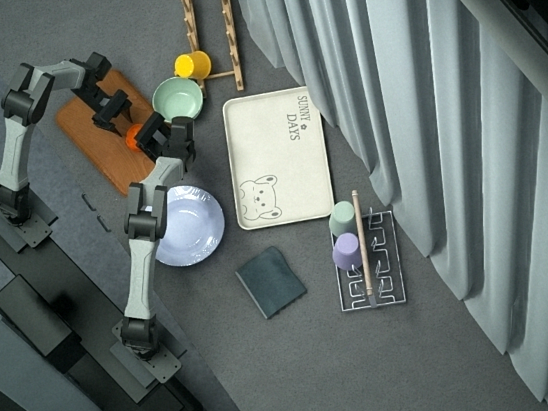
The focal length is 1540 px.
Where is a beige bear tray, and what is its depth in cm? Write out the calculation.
Location: (263, 191)
Opposite edges: (230, 165), (325, 150)
Size in the image = √((325 - 230)² + (165 - 150)²) = 96 px
Actual size ≈ 25.9 cm
Distance from the camera = focal length × actual size / size in the image = 1540 × 25.9 / 96 = 415.5 cm
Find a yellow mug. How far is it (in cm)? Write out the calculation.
Location: (195, 70)
Opposite edges: (175, 62), (211, 67)
Size in the image = √((211 - 175)² + (67 - 62)²) = 36 px
Actual size ≈ 9.9 cm
Distance from the camera = focal length × actual size / size in the image = 1540 × 9.9 / 36 = 423.5 cm
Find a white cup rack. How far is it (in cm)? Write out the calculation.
Location: (361, 239)
Opposite edges: (356, 190), (374, 307)
Size in the image = √((374 - 356)² + (307 - 190)²) = 118 px
Actual size ≈ 30.6 cm
Distance from the camera = focal length × actual size / size in the image = 1540 × 30.6 / 118 = 399.4 cm
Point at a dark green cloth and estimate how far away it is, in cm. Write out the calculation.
Location: (277, 282)
Opposite edges: (254, 257), (286, 304)
Size in the image = √((286 - 254)² + (304 - 257)²) = 57 px
Actual size ≈ 15.4 cm
Distance from the camera = focal length × actual size / size in the image = 1540 × 15.4 / 57 = 416.1 cm
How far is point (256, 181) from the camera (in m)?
4.125
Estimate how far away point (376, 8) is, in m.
2.895
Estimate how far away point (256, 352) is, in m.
3.983
